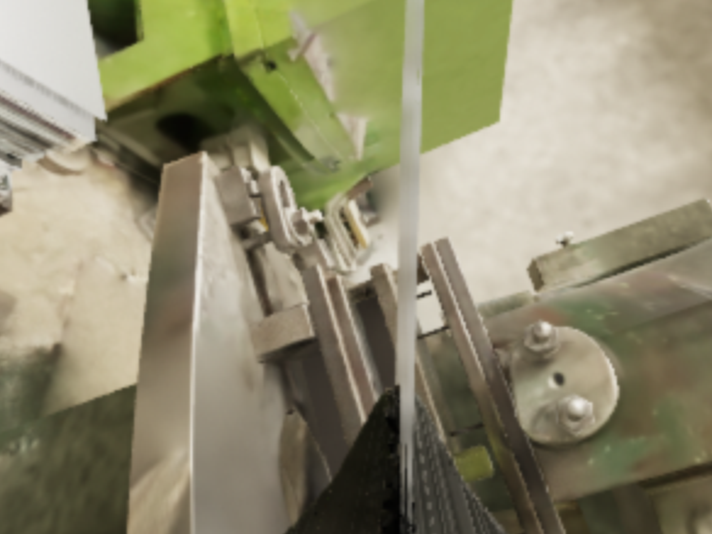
The lateral offset of the machine component @ (552, 371) from the gripper fingertips is 160 mm to the right.
The fingertips would draw even with the machine component @ (552, 371) after a forward move of 276 mm.
